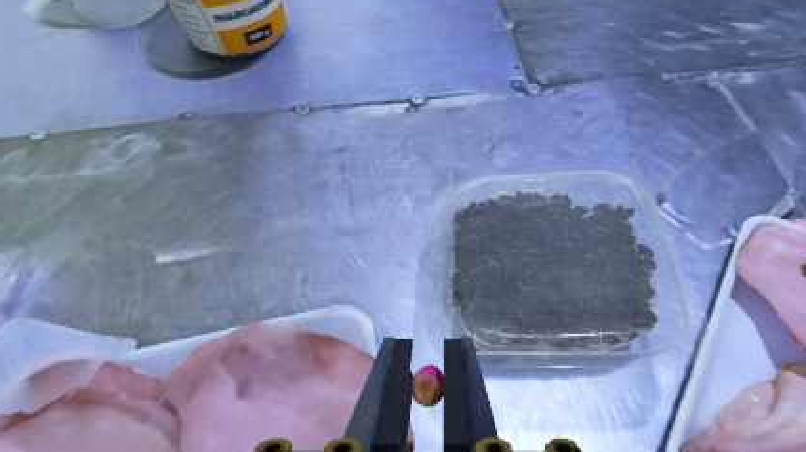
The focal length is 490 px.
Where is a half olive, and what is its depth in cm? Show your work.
Pixel: (431, 376)
Edges: (427, 366), (427, 407)
Size in the image = 407 - 366 = 41 px
Physical size ≈ 1.7 cm
Depth = focal length · physical size / size in the image = 490 · 1.7 / 41 = 20.3 cm
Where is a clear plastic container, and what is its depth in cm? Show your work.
Pixel: (492, 250)
Edges: (426, 280), (685, 269)
Size in the image = √((685 - 426)² + (280 - 269)²) = 259 px
Physical size ≈ 14.9 cm
Depth = focal length · physical size / size in the image = 490 · 14.9 / 259 = 28.2 cm
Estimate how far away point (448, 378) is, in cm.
17.3
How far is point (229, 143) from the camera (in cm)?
40.2
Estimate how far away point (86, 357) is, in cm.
27.3
